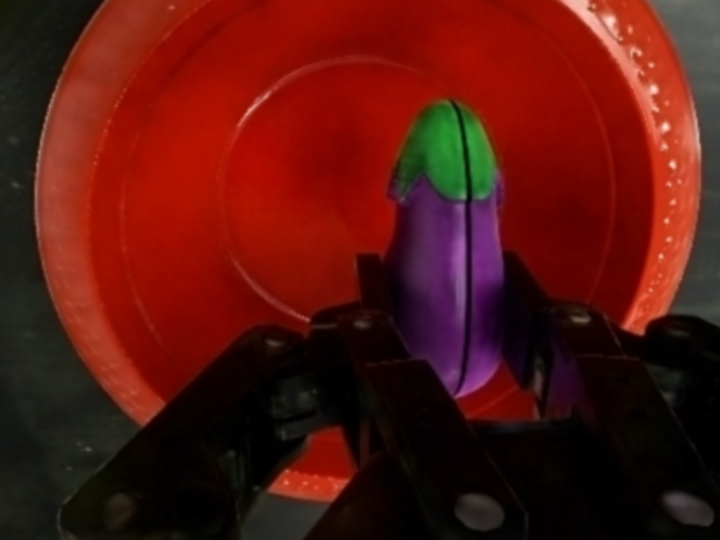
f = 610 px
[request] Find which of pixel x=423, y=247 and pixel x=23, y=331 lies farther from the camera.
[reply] Pixel x=23, y=331
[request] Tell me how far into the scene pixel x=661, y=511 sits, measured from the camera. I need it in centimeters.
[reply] 7.4 centimetres
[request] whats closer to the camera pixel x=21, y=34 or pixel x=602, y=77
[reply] Pixel x=602, y=77
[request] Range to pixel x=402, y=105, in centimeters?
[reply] 19.6 centimetres
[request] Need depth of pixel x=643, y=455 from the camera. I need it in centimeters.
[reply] 8.4 centimetres
